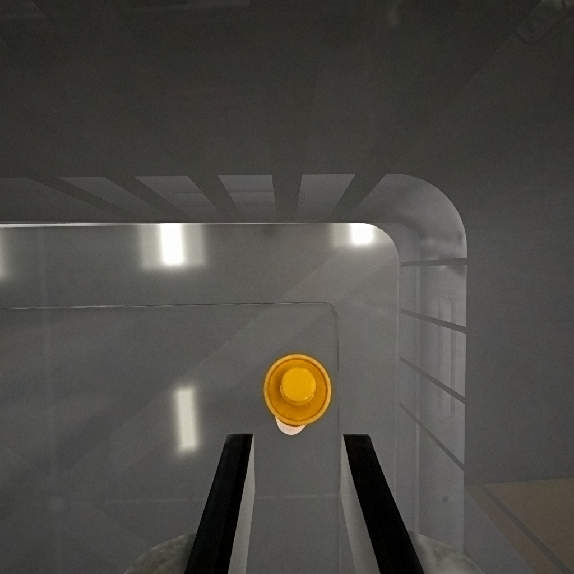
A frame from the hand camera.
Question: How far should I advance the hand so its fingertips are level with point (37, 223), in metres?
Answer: 0.118 m

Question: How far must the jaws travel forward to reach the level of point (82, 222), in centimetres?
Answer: 11.9 cm

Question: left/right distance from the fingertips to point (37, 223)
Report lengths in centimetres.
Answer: left: 16.9 cm

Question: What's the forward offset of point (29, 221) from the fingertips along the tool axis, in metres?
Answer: 0.116 m

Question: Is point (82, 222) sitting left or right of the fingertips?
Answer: left

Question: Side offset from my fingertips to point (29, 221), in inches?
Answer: left: 6.8 in

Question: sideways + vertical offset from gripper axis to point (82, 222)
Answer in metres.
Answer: left: 0.139 m / up: 0.072 m

